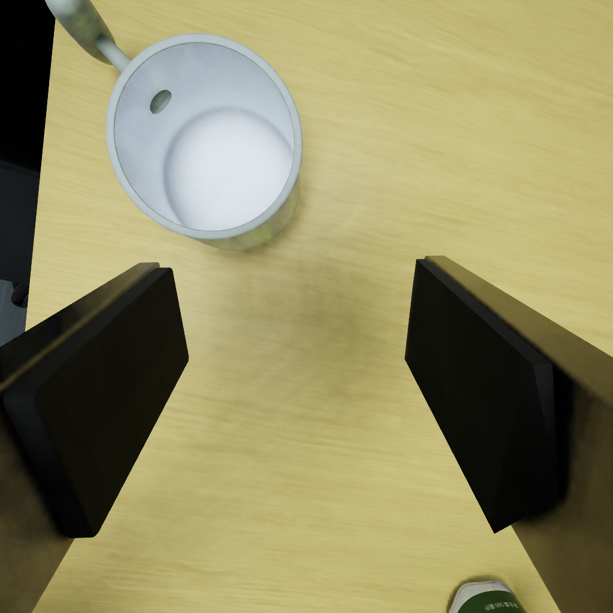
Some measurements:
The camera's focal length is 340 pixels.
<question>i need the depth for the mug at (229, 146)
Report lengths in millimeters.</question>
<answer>~218 millimeters.</answer>
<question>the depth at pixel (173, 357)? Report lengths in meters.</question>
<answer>~0.070 meters.</answer>
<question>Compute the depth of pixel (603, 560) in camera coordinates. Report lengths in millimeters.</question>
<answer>~30 millimeters.</answer>
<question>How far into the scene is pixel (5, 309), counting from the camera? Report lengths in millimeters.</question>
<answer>~934 millimeters.</answer>
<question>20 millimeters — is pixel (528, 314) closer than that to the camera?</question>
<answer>No.</answer>
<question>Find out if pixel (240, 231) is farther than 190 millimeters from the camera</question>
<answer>No.</answer>
